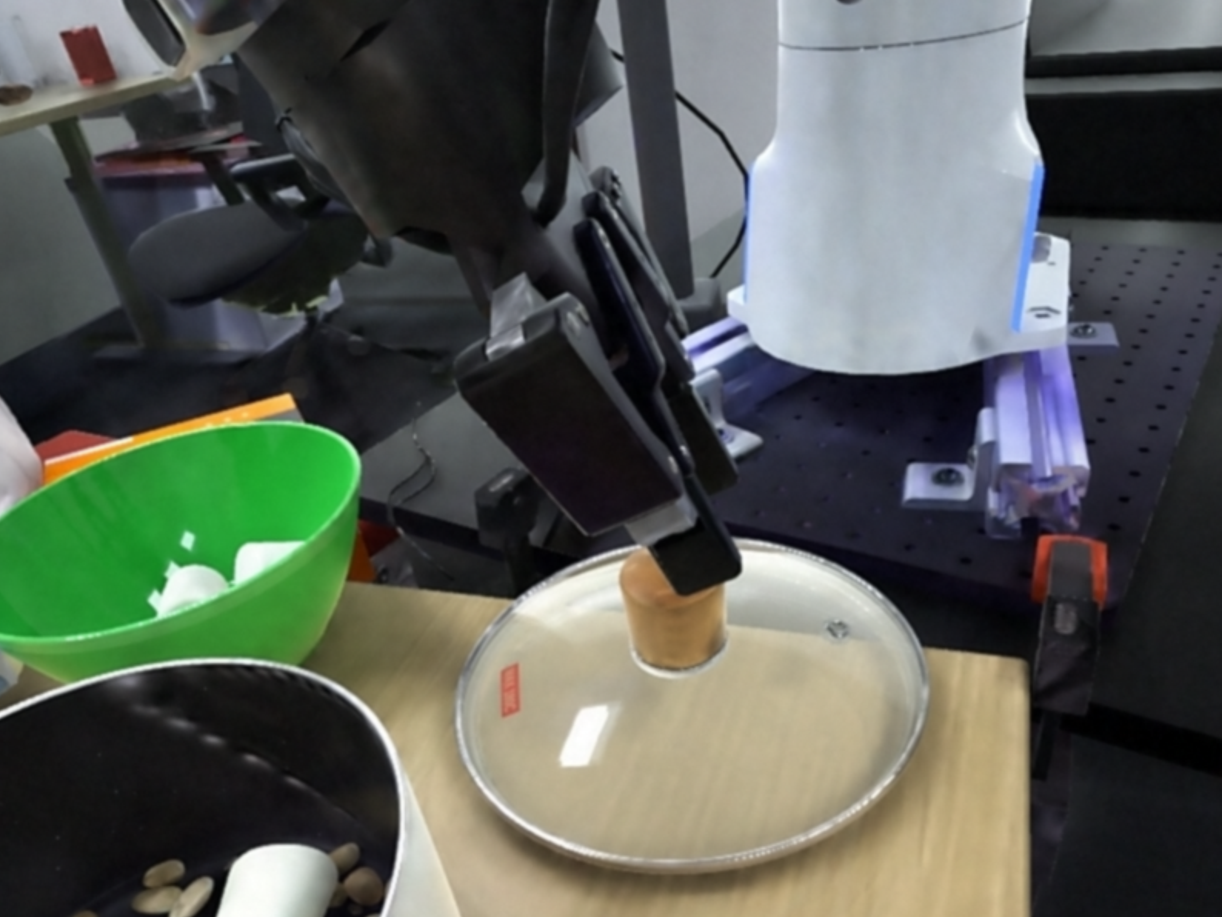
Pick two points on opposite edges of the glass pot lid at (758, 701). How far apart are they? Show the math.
Real size: about 16.5 cm
Endpoints: (454, 725), (929, 688)
Apparent size = sqrt((929 - 454)^2 + (725 - 688)^2) = 476 px
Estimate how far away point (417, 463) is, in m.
0.575
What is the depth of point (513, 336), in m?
0.191
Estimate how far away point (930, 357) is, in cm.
44.5
